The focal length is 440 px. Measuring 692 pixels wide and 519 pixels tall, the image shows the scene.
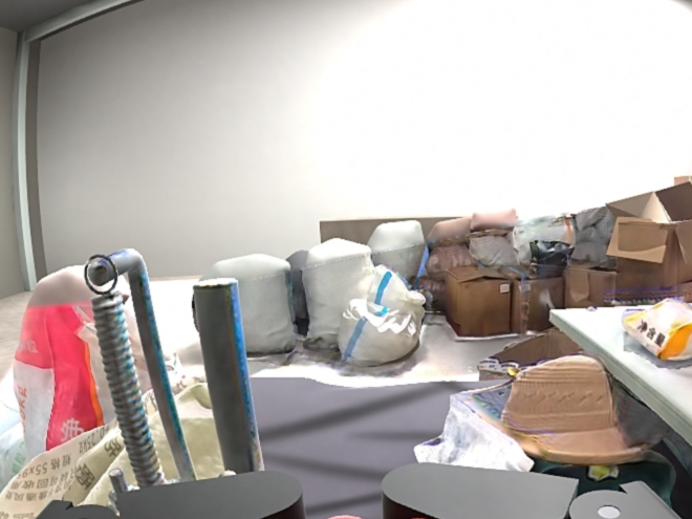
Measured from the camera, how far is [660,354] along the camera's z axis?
1.618ft

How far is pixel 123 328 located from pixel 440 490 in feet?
0.411

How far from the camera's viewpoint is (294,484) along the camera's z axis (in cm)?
11.5

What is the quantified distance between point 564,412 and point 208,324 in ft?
1.602

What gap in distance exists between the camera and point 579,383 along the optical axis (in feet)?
1.752

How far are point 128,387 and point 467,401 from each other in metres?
0.599

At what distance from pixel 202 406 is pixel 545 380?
471mm

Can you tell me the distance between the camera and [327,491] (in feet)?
1.974

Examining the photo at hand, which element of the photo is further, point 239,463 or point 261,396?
point 261,396

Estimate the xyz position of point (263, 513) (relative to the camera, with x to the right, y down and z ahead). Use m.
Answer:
(-0.022, 0.066, 0.100)

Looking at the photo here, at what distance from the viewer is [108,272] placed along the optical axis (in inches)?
5.72

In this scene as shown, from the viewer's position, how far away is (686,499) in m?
0.428

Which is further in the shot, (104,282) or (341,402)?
(341,402)

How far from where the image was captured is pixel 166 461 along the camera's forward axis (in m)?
0.446

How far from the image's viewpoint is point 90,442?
1.955ft

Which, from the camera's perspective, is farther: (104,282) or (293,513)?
(104,282)

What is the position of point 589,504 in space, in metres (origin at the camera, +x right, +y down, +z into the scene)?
(0.061, 0.061, 0.085)
